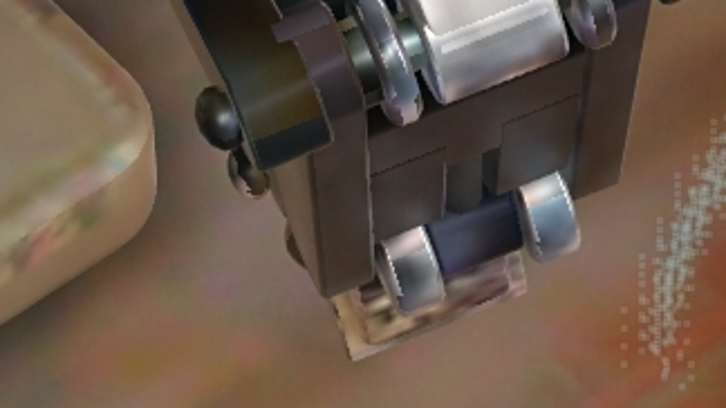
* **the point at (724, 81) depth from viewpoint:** 0.517 meters
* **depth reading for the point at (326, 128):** 0.311 meters
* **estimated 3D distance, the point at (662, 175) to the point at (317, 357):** 0.050 meters
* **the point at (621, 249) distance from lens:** 0.501 meters
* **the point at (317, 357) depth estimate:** 0.491 meters
